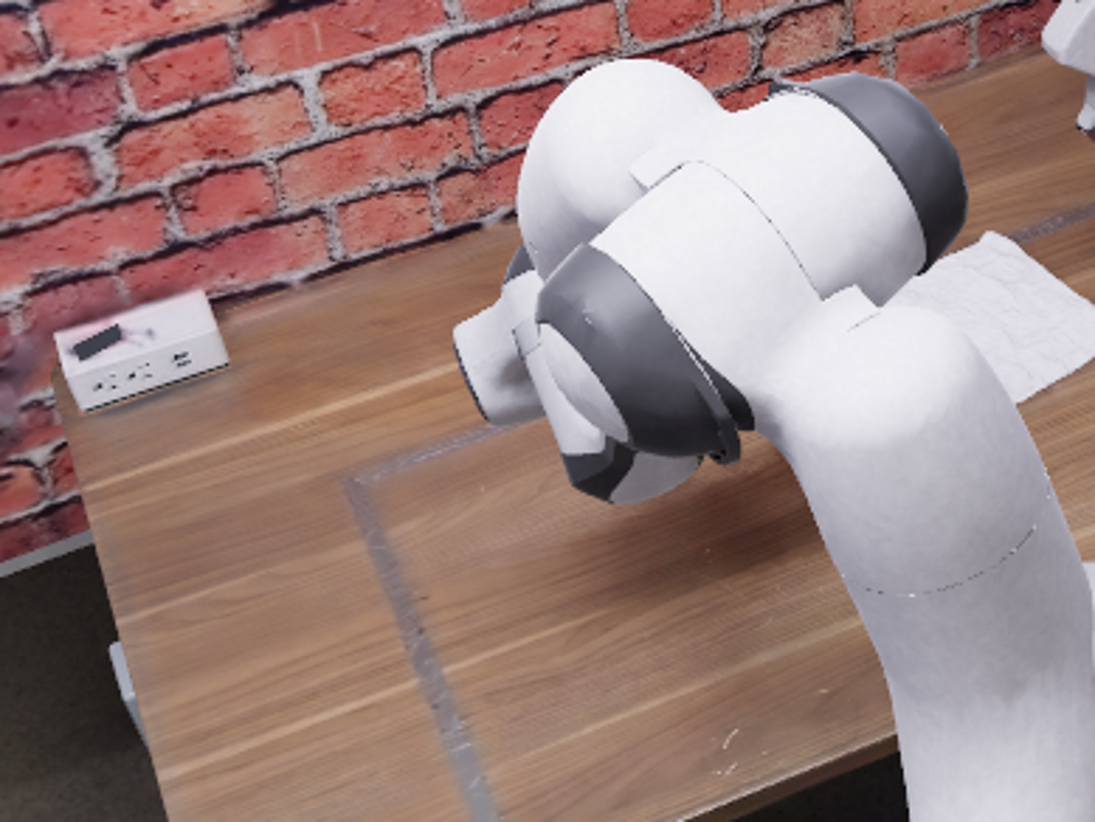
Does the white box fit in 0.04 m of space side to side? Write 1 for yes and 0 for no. 0
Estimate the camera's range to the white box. Depth: 1.8 m.
